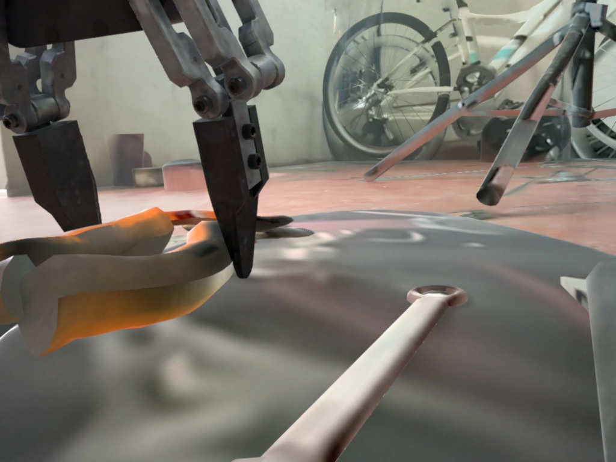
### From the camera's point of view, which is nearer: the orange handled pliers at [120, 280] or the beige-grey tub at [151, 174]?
orange handled pliers

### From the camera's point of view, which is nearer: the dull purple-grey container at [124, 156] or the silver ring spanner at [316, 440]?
silver ring spanner

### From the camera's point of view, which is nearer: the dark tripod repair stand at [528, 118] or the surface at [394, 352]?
surface at [394, 352]

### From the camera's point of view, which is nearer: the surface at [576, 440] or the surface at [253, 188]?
surface at [576, 440]

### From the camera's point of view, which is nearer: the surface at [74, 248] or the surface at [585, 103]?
surface at [74, 248]

